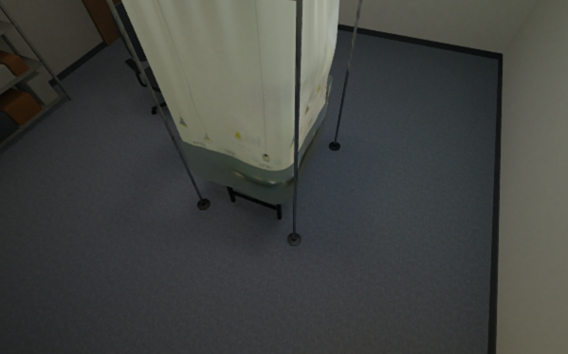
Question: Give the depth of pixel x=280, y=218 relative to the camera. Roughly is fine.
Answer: about 2.6 m

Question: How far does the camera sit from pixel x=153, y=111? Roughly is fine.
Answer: about 3.5 m

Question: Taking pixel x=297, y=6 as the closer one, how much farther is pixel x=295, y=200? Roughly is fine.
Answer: about 1.0 m

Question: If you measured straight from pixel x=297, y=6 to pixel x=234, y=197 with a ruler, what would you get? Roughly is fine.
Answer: about 2.0 m

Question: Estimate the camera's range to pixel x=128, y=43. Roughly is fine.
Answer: about 1.5 m

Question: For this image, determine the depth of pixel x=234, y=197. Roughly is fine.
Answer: about 2.7 m

